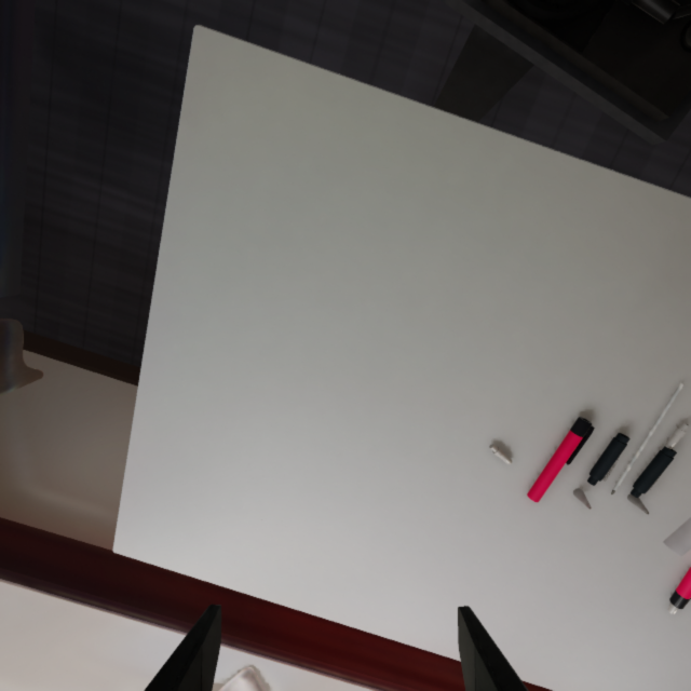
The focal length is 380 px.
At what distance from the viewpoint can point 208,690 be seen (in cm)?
9.5

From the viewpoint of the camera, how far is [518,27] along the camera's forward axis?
22.2cm

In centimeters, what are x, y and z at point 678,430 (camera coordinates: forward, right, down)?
(29.1, 25.5, 6.5)

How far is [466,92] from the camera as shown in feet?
1.227

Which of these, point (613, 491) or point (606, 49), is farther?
point (613, 491)

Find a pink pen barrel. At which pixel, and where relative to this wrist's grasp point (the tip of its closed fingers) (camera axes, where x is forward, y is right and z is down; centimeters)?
(576, 442), offset (18.9, 17.9, -1.0)

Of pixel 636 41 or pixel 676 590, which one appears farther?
pixel 676 590

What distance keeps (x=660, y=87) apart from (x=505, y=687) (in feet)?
0.973

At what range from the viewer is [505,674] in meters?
0.081

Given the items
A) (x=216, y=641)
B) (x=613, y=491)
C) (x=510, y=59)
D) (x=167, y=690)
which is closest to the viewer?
(x=167, y=690)

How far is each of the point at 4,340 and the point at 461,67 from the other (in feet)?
3.552

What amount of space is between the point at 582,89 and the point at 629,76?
0.024 meters

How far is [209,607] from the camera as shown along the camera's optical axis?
0.335ft

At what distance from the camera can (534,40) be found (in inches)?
8.79

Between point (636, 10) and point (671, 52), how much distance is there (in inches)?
1.19

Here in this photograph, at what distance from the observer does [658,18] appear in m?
0.199

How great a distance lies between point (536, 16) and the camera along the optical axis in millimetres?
211

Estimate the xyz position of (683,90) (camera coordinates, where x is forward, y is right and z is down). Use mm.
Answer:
(216, 193, -145)
